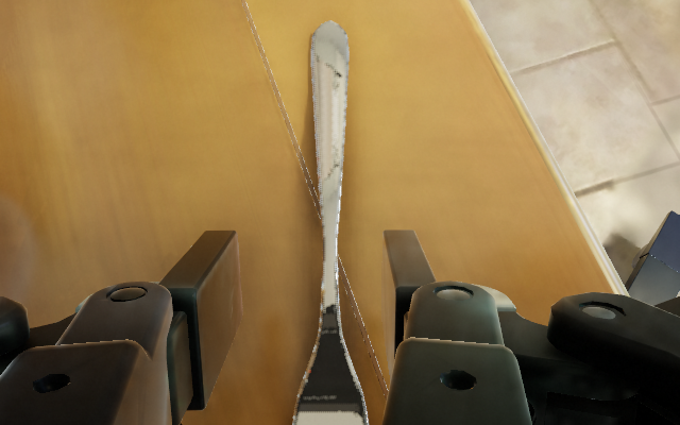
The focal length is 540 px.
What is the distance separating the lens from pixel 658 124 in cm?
118.5

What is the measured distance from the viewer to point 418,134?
18.8 centimetres

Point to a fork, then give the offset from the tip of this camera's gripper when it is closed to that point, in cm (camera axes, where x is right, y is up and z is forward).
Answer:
[327,363], offset (0.3, -2.9, 3.2)

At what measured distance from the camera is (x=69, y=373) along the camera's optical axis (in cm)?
4.9

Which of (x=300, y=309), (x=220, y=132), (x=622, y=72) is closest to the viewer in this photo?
(x=300, y=309)

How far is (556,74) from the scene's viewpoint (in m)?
1.228

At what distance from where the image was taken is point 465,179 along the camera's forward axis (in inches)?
7.18

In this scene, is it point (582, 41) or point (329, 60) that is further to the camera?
point (582, 41)

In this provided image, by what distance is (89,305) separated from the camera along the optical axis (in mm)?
73

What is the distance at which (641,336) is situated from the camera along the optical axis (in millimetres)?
64

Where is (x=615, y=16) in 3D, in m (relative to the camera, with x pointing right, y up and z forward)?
(0.652, 0.464, 1.286)

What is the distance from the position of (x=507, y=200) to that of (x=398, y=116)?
1.85 inches

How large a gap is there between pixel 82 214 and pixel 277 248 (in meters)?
0.065

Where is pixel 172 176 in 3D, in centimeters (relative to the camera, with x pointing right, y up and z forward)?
(-5.6, 1.2, 18.2)

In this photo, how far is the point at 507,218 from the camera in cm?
17.8

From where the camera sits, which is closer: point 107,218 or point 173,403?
point 173,403

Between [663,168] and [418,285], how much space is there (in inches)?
49.63

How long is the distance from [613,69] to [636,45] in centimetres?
9.4
